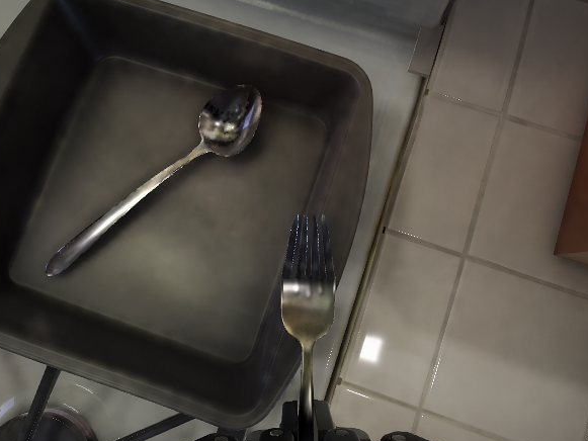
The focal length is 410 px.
- which nearer the burner grate @ 128,439 or the silver fork @ 310,310: the silver fork
- estimated 3D distance, the spot at pixel 48,361 to the silver fork @ 310,310: 0.146 meters
- the silver spoon @ 238,107 depth from viewpoint: 0.279 meters
- the spot at pixel 574,437 z-depth: 0.271 meters
- camera-to-spot at pixel 569,84 distance: 0.308 meters
- sensor-to-spot at pixel 444,318 distance: 0.284 meters
